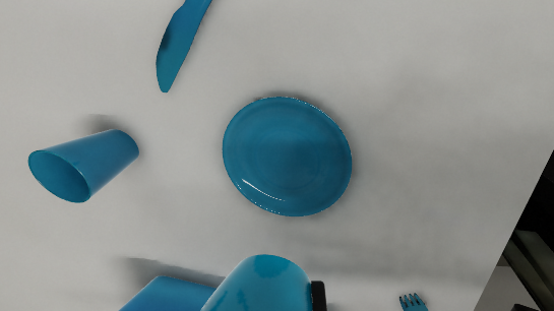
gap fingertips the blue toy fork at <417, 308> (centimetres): 19.1
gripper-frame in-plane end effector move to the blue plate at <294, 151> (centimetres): left 1.0, up 4.8
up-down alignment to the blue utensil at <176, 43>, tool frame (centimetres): up 12.0
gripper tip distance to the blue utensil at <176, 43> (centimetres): 17.1
